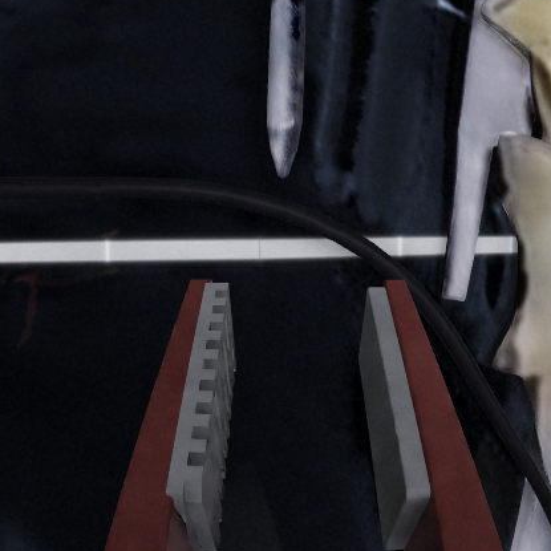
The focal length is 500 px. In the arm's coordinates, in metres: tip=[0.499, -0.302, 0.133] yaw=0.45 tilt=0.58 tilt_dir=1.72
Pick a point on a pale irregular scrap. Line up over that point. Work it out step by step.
Pale irregular scrap: at (499, 69)
Going straight down, the gripper lands at: (255, 288)
Gap right in the picture: about 0.085 m
Gap up in the picture: about 0.075 m
Picture right, in the arm's axes = (cos(yaw), sin(yaw)) = (cos(0.45), sin(0.45)) = (0.900, 0.435)
Picture up, in the arm's axes = (-sin(yaw), cos(yaw)) = (-0.435, 0.900)
Move = gap right * picture right + gap up * picture up = 0.085 * (0.900, 0.435) + 0.075 * (-0.435, 0.900) = (0.044, 0.104) m
New position = tip + move = (0.499, -0.302) + (0.044, 0.104) = (0.543, -0.198) m
Length of the move = sqrt(0.044^2 + 0.104^2) = 0.113 m
Lined up before moving (within 0.02 m)? 0.113 >= 0.02, so no
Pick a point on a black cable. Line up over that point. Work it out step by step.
Black cable: at (161, 187)
Going straight down, the gripper lands at: (255, 288)
Gap right in the picture: about -0.027 m
Gap up in the picture: about 0.029 m
Picture right, in the arm's axes = (cos(yaw), sin(yaw)) = (cos(0.45), sin(0.45)) = (0.900, 0.435)
Picture up, in the arm's axes = (-sin(yaw), cos(yaw)) = (-0.435, 0.900)
Move = gap right * picture right + gap up * picture up = -0.027 * (0.900, 0.435) + 0.029 * (-0.435, 0.900) = (-0.037, 0.014) m
New position = tip + move = (0.499, -0.302) + (-0.037, 0.014) = (0.462, -0.288) m
Length of the move = sqrt((-0.037)^2 + 0.014^2) = 0.040 m
Lined up before moving (within 0.02 m)? 0.040 >= 0.02, so no
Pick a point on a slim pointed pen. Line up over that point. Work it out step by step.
Slim pointed pen: at (282, 133)
Going straight down, the gripper lands at: (255, 288)
Gap right in the picture: about 0.006 m
Gap up in the picture: about 0.044 m
Picture right, in the arm's axes = (cos(yaw), sin(yaw)) = (cos(0.45), sin(0.45)) = (0.900, 0.435)
Picture up, in the arm's axes = (-sin(yaw), cos(yaw)) = (-0.435, 0.900)
Move = gap right * picture right + gap up * picture up = 0.006 * (0.900, 0.435) + 0.044 * (-0.435, 0.900) = (-0.014, 0.042) m
New position = tip + move = (0.499, -0.302) + (-0.014, 0.042) = (0.485, -0.260) m
Length of the move = sqrt((-0.014)^2 + 0.042^2) = 0.044 m
Lined up before moving (within 0.02 m)? 0.044 >= 0.02, so no
